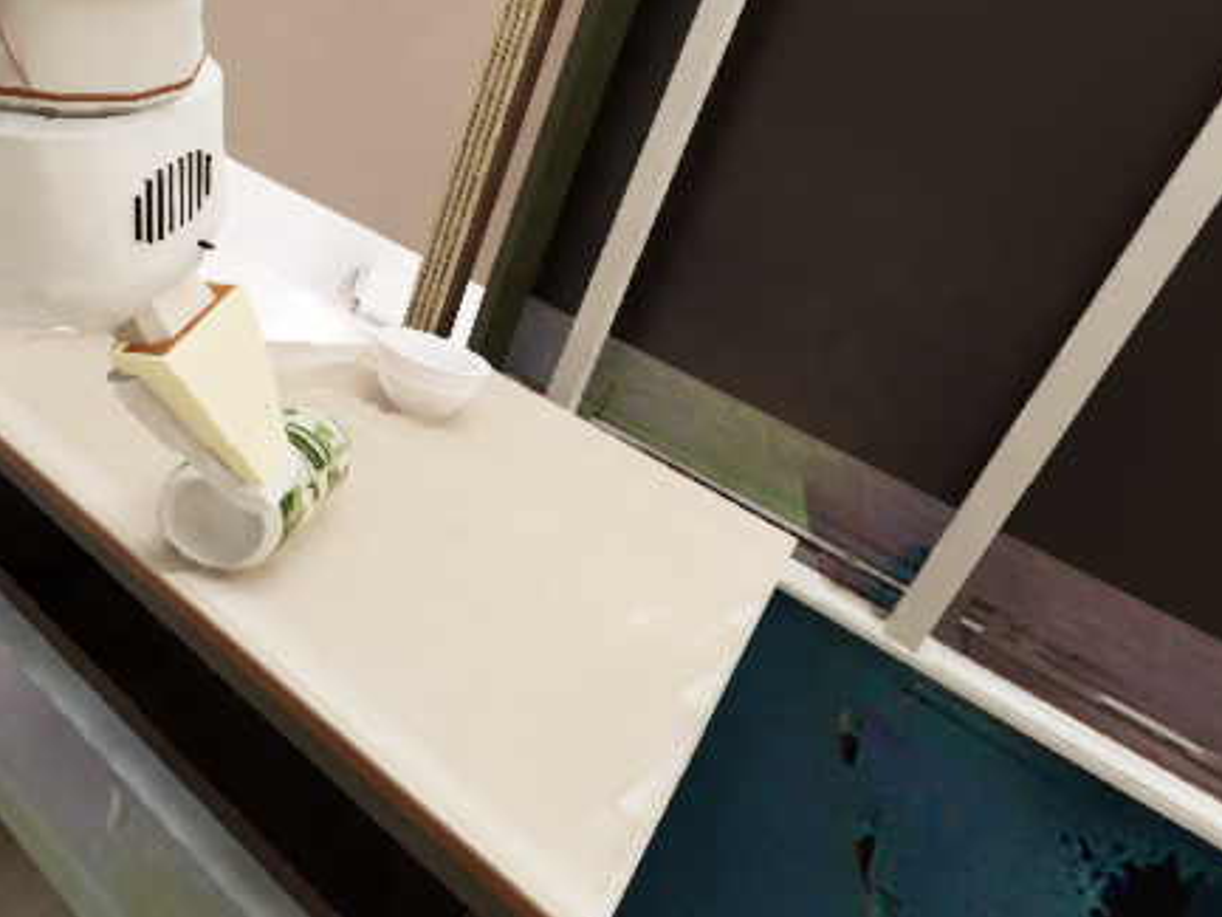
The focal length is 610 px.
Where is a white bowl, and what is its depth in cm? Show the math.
Pixel: (413, 373)
Opposite edges: (375, 357), (476, 391)
Size in the image = √((476 − 375)² + (391 − 357)²) = 107 px
Physical size ≈ 10.6 cm
Depth = focal length × physical size / size in the image = 610 × 10.6 / 107 = 60.4 cm
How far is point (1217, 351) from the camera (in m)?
0.722
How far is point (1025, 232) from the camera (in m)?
0.782
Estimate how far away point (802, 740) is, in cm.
88.0
